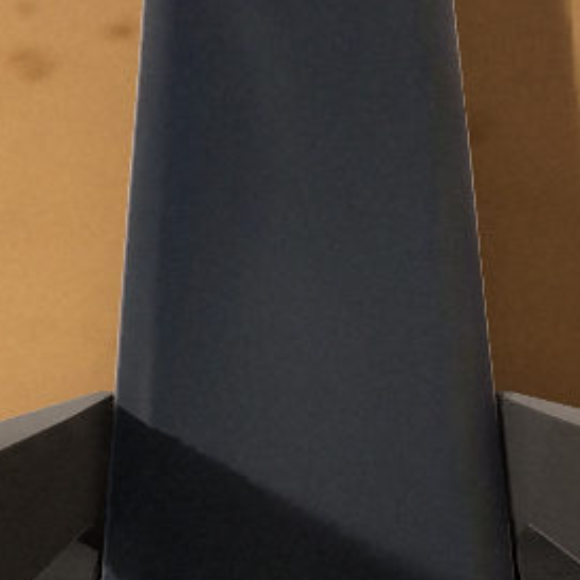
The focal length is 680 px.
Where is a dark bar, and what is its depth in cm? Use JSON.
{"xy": [273, 290], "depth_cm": 6.4}
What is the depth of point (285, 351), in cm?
6.2
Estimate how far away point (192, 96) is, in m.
0.071
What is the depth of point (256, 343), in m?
0.063
